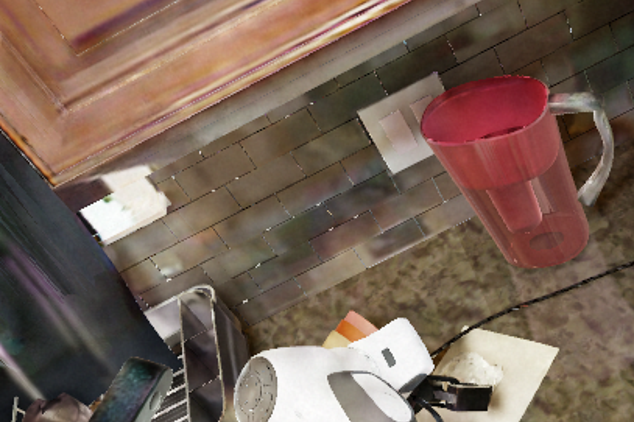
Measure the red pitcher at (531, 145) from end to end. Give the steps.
Actual span ≈ 24.1 cm
Endpoints: (486, 78), (588, 227)
Span in the image = sqrt((588 - 486)^2 + (227 - 78)^2) = 181 px
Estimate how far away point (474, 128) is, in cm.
122.1
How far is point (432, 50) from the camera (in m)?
1.20
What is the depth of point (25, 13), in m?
0.76
